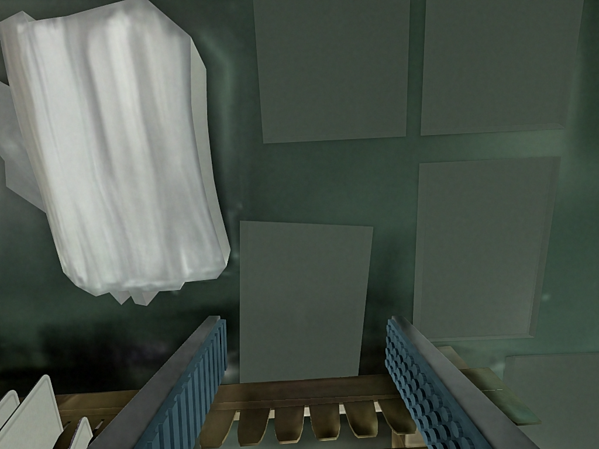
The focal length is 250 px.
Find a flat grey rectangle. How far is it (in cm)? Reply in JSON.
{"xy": [299, 284], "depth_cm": 12.4}
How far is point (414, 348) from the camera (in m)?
0.086
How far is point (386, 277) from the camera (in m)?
0.125
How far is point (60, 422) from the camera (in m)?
0.100
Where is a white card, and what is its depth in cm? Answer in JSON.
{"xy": [81, 441], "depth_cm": 8.9}
